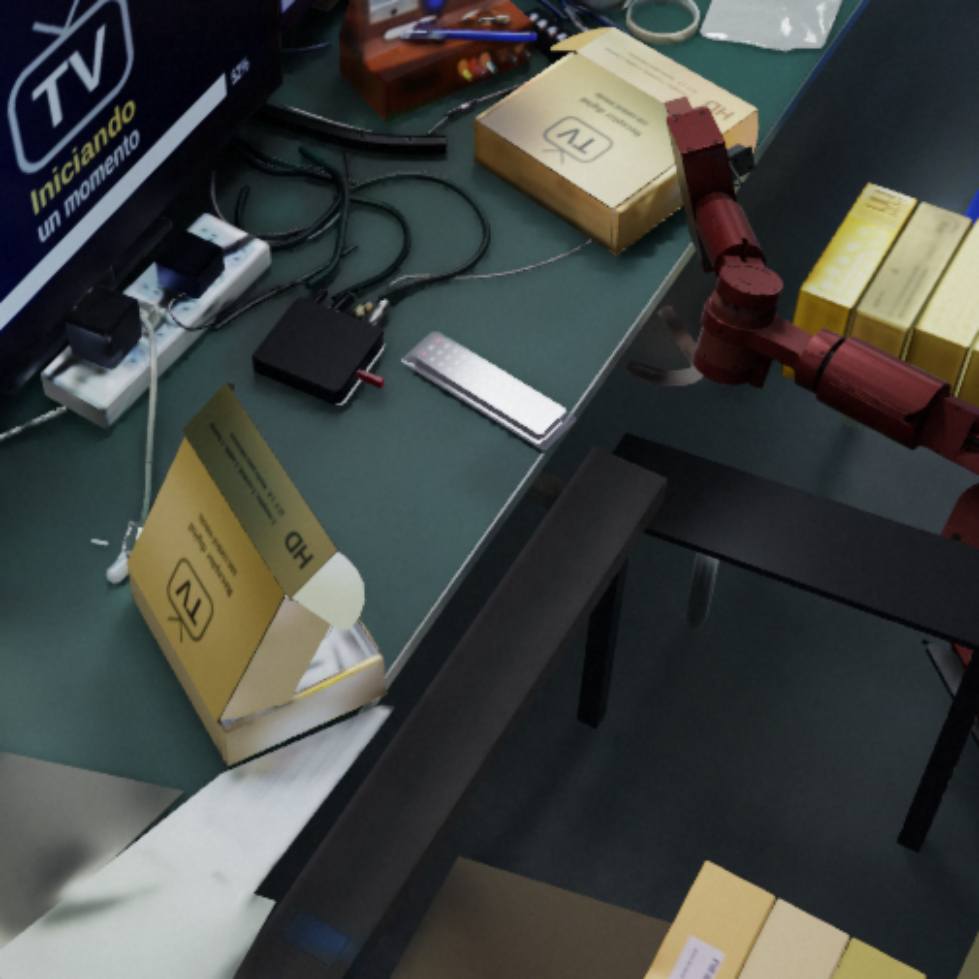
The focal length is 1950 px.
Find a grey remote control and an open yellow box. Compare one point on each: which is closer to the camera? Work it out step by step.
Grey remote control: pixel (536, 417), depth ≈ 197.2 cm
Open yellow box: pixel (227, 565), depth ≈ 169.5 cm
Depths: 169.5 < 197.2
Answer: open yellow box
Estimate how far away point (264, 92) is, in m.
2.23
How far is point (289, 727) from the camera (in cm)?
176.1
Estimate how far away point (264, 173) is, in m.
2.26
